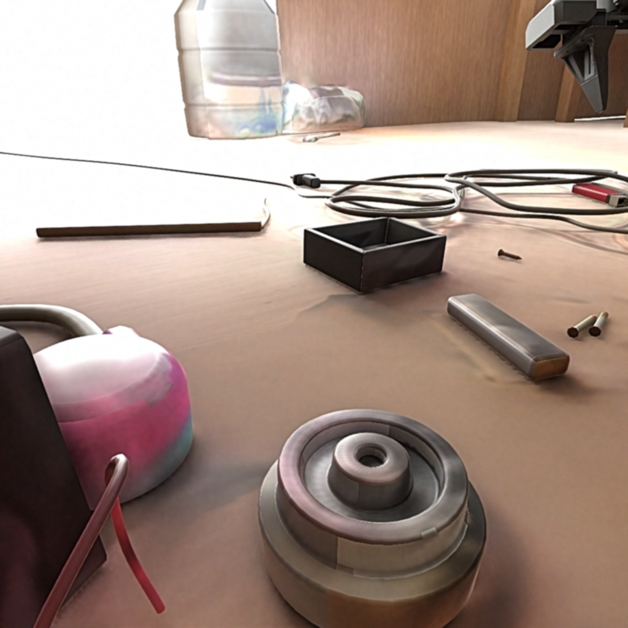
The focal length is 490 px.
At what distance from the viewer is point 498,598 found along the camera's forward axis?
13.0 centimetres

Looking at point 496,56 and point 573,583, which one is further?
point 496,56

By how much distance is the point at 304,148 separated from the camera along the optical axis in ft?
3.409

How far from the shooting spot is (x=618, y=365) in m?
0.233

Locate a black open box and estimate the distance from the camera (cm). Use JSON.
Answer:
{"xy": [347, 251], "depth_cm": 32.3}

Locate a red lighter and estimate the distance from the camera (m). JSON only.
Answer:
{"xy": [601, 195], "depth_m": 0.544}

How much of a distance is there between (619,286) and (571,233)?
13.2 cm

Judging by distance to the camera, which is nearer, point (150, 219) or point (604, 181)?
point (150, 219)

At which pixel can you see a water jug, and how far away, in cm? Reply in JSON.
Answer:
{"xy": [245, 37], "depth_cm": 109.8}

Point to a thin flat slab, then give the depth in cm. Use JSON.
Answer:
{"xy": [138, 230], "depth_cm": 45.5}

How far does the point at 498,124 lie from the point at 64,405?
1.593m

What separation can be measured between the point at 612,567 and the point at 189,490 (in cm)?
13.0

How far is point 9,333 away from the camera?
0.360ft

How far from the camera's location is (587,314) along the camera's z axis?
11.24 inches

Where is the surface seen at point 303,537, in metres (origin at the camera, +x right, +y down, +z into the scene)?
(-0.003, 0.056, 0.123)

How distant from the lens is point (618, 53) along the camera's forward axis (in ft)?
5.858

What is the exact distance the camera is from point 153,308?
1.008 feet

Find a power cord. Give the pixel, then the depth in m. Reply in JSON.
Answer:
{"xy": [302, 179], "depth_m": 0.668}

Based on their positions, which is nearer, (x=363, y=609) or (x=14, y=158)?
(x=363, y=609)

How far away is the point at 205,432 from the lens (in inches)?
7.70

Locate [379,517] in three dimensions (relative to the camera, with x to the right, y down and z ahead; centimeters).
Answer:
(1.7, 5.2, 12.5)

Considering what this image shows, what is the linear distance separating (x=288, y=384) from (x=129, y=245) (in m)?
0.273

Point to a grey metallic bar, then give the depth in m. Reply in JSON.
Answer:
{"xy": [526, 341], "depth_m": 0.234}
